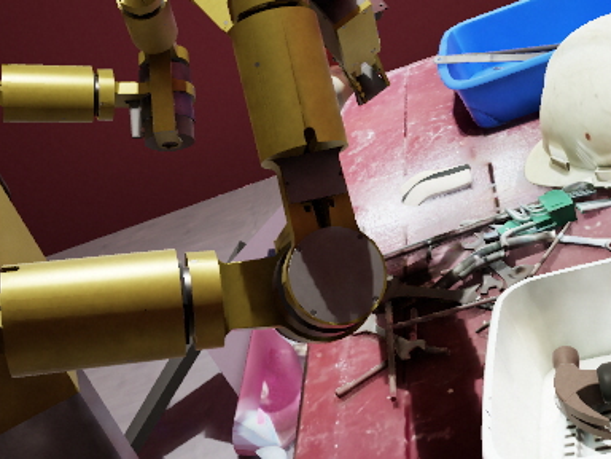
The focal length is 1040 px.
How far away from the viewer does the silver combination wrench at (x=583, y=241) sit? Answer in metres. Leave out the unit. Answer: 1.099
distance camera the surface at (x=304, y=19)
Answer in metres. Leave out the unit. Answer: 0.755
Pick the nearer of the surface at (x=505, y=32) and the surface at (x=18, y=254). Answer: surface at (x=18, y=254)
How far does the camera sit from the surface at (x=592, y=212)? Answer in metres. Leave out the unit. Answer: 1.152
